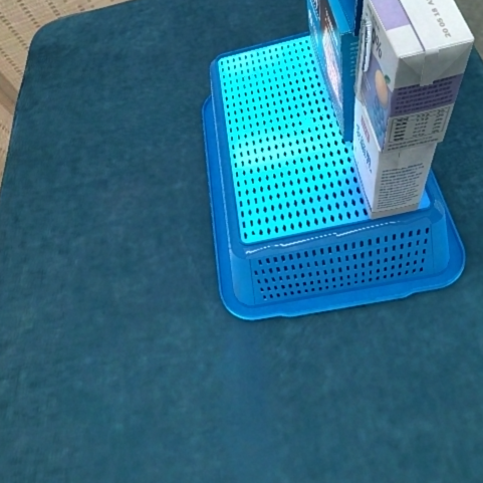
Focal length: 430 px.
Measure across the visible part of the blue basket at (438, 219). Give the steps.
Physical size ≈ 32.5 cm
Edges: (301, 33), (348, 307)
Size in the image = √((348 - 301)² + (307 - 33)²) = 278 px
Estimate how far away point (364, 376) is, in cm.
42.1
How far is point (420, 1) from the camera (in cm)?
23.5
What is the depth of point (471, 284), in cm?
44.0
